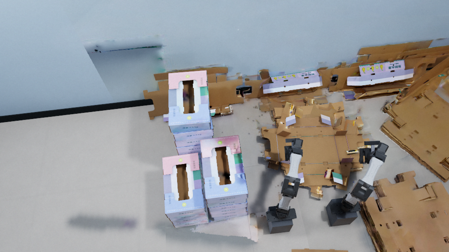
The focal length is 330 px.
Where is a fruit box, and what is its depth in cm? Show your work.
Pixel: (216, 174)
Opposite edges: (219, 137), (227, 201)
Size in pixels = sqrt((227 - 219)**2 + (201 - 137)**2) = 64 px
True size ~ 40.7 cm
Depth = focal length * true size / size in pixels = 330 * 40.7 / 64 = 209.9 cm
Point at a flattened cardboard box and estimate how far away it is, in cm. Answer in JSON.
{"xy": [430, 141], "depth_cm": 266.3}
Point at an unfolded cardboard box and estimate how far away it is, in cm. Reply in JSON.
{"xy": [314, 155], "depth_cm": 262.4}
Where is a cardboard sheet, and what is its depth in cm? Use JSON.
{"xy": [383, 70], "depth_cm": 283.9}
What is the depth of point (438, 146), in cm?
263.7
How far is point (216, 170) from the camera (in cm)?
203.4
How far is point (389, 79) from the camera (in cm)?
286.7
